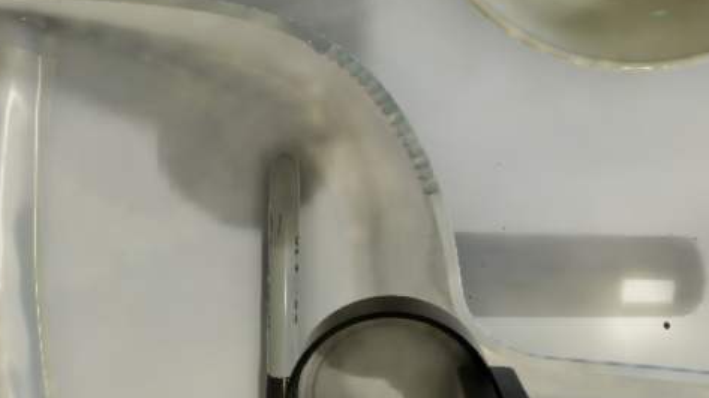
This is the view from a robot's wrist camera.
<question>How far does the marker pen at pixel column 287, row 347 lie from the point of view of this shot (centimetres)? A rough figure will do. Answer in JSON.</question>
<answer>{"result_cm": 26}</answer>
<question>For this image, determine the depth of the spot at column 176, row 111. [centimetres] A rough figure will do. Answer in JSON.</question>
<answer>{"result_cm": 25}</answer>
<question>Give me the range from the camera to the spot at column 588, row 187. [centimetres] A rough figure will do. Answer in JSON.</question>
<answer>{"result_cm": 25}</answer>
<question>In terms of depth, which comes first from the camera: the spot at column 663, row 391 or the spot at column 131, row 169? Answer in JSON.</question>
<answer>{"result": "spot at column 663, row 391"}</answer>
<question>Where along the depth axis is the spot at column 690, row 39, counting from the camera (centimetres)? A rough figure will do. Answer in JSON.</question>
<answer>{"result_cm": 20}</answer>
<question>From where this photo was taken, how far away is the spot at column 592, row 238 (centimetres)? A rough figure will do. Answer in JSON.</question>
<answer>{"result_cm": 26}</answer>
<question>Need depth of the spot at column 6, row 78 from the camera. [centimetres] A rough figure will do. Answer in JSON.</question>
<answer>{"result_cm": 24}</answer>
